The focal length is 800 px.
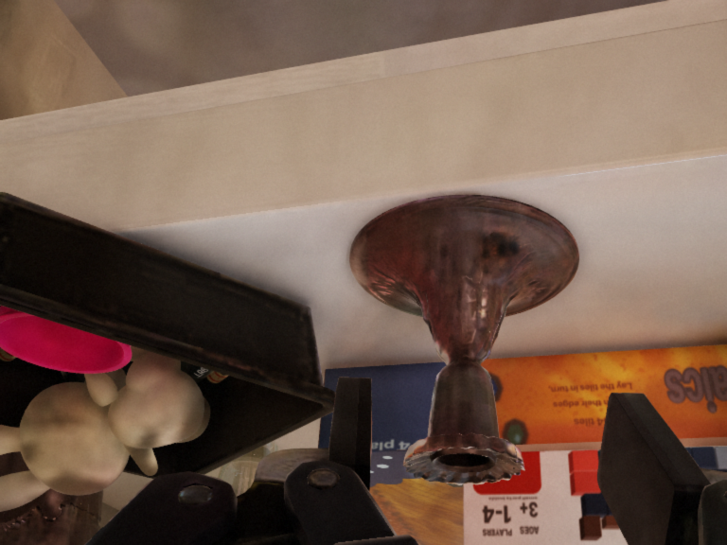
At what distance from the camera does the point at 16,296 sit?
281 millimetres

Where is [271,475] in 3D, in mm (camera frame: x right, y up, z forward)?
(-15, -33, 130)

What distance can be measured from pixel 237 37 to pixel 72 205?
0.443m

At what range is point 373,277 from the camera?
1.114ft

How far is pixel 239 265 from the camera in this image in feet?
1.148

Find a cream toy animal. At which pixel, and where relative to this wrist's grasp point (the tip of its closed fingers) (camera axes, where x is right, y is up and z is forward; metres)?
[90,438], offset (-0.158, -0.049, 0.218)

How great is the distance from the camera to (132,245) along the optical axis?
13.06 inches

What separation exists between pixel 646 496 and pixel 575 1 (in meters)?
0.630

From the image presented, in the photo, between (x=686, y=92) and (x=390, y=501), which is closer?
(x=686, y=92)

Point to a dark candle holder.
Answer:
(423,261)

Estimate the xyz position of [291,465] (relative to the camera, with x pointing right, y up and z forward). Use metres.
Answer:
(-0.012, -0.032, 0.134)

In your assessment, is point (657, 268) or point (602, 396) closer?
point (657, 268)

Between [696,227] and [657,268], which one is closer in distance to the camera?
[696,227]

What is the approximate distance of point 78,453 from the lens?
0.385 metres

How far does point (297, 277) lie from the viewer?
0.356 meters

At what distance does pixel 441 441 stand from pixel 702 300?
0.151 metres

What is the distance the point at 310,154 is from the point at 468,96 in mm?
67

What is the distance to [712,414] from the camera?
368mm

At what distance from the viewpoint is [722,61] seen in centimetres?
28.7
